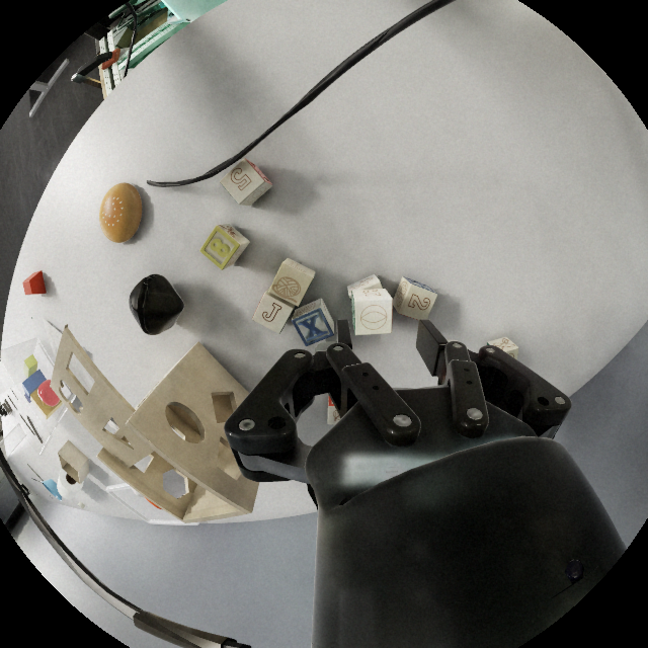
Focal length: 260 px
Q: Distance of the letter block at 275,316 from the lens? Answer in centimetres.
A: 23.5 cm
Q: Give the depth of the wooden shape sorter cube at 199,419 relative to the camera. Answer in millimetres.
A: 218 mm
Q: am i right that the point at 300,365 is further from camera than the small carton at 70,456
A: no
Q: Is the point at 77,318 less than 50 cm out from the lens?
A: yes
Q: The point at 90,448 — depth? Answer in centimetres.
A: 42.5 cm
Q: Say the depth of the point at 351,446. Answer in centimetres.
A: 7.2 cm
